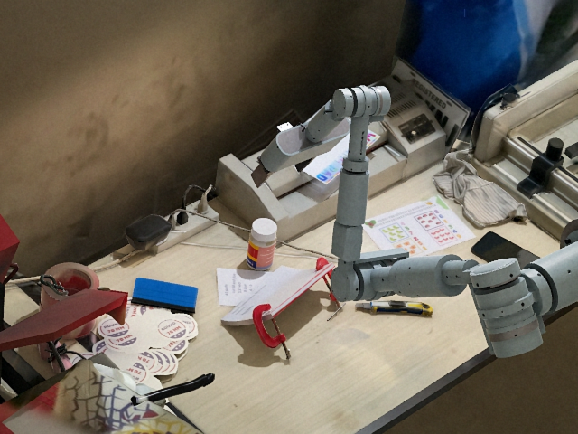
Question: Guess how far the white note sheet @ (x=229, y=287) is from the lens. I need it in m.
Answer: 4.59 meters.

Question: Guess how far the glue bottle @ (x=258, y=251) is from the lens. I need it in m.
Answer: 4.61 meters.

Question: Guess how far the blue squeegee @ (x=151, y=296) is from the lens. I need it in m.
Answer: 4.54 meters.

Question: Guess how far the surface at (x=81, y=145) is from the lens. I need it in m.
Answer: 4.63 meters.

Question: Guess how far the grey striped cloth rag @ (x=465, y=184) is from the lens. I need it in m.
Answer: 4.88 meters.

